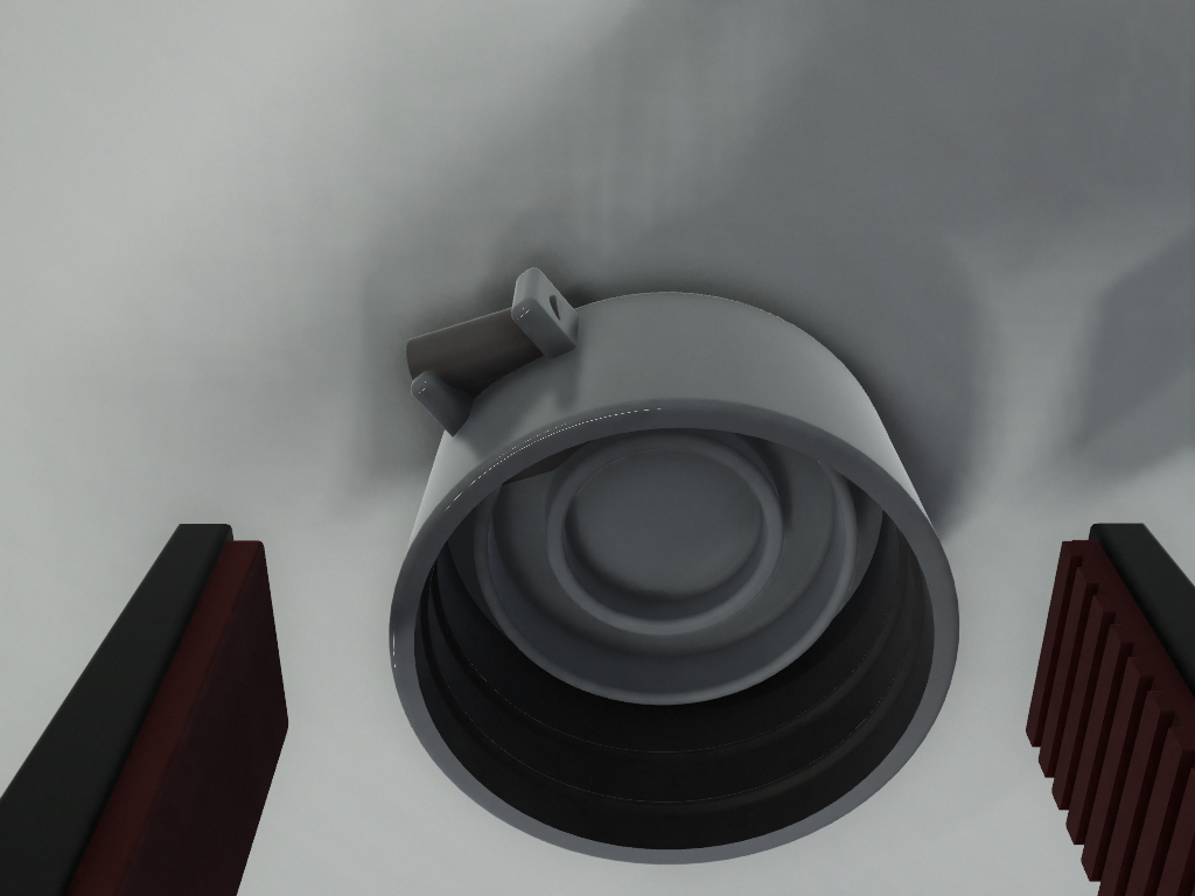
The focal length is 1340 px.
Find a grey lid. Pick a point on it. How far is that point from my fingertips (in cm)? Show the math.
Where the fingertips would meet: at (656, 597), depth ≈ 12.7 cm
Grey lid: at (665, 655), depth ≈ 15.8 cm
Ahead = object depth - fingertip depth = 15.8 - 12.7 = 3.1 cm
Right of the fingertips ≈ 0.2 cm
Down from the fingertips ≈ 1.0 cm
Total distance = √(ahead² + right² + down²) = √(3.1² + 0.2² + 1.0²) = 3.3 cm
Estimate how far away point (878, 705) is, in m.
0.136
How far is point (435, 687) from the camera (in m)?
0.134
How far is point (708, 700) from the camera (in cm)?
15.8
